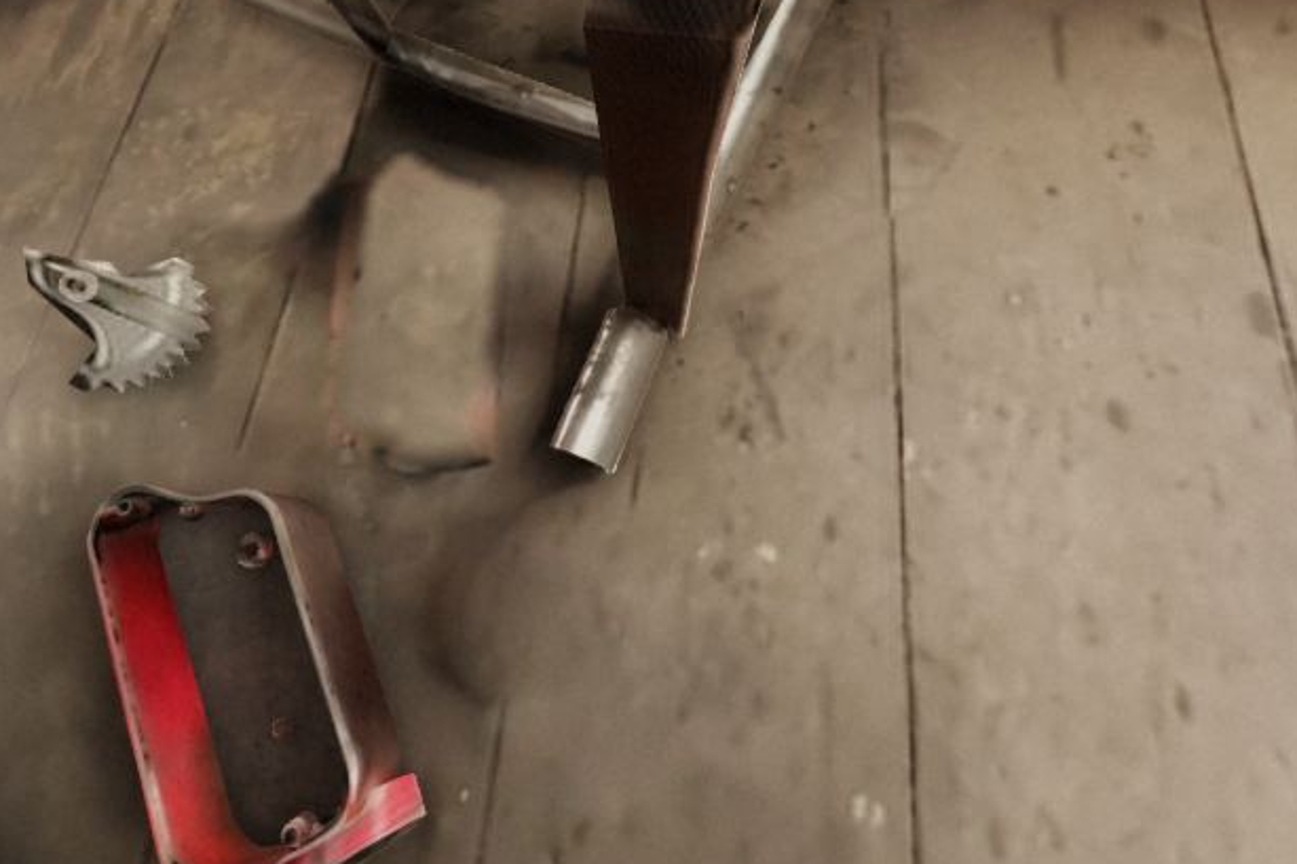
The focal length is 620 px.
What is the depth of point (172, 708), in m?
0.293
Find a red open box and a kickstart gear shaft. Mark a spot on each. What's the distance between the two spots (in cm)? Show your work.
Red open box: at (258, 590), depth ≈ 32.7 cm
Kickstart gear shaft: at (98, 296), depth ≈ 35.3 cm
Gap across the image ≈ 18.9 cm
Depth gap = 35.3 − 32.7 = 2.6 cm
Straight-line distance = √(gap across the image² + depth gap²) = √(18.9² + 2.6²) = 19.1 cm
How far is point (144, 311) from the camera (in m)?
0.364
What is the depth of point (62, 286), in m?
0.296
